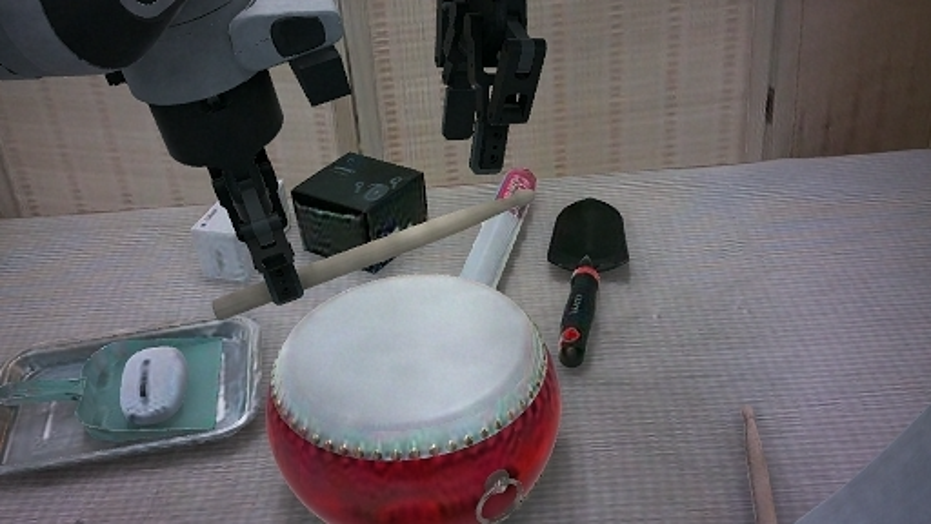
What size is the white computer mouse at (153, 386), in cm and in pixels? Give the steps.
True size ≈ 5.8 cm
Opposite edges: (122, 386), (187, 386)
Size in pixels = 187 − 122 = 65 px
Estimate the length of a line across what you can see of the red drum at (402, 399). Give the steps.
True size ≈ 22.8 cm
Opposite edges: (267, 399), (561, 399)
Size in pixels = 561 − 267 = 294 px
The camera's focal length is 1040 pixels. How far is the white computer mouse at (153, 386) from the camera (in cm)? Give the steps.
Distance = focal length × true size / size in pixels = 1040 × 5.8 / 65 = 92.8 cm
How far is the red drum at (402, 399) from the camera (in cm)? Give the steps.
Distance = focal length × true size / size in pixels = 1040 × 22.8 / 294 = 80.7 cm
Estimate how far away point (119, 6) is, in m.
0.474
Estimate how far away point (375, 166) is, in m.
1.185
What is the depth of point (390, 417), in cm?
74.5
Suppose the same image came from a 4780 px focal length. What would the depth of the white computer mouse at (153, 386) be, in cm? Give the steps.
Distance = focal length × true size / size in pixels = 4780 × 5.8 / 65 = 426.5 cm
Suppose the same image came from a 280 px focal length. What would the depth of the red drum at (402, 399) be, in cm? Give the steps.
Distance = focal length × true size / size in pixels = 280 × 22.8 / 294 = 21.7 cm
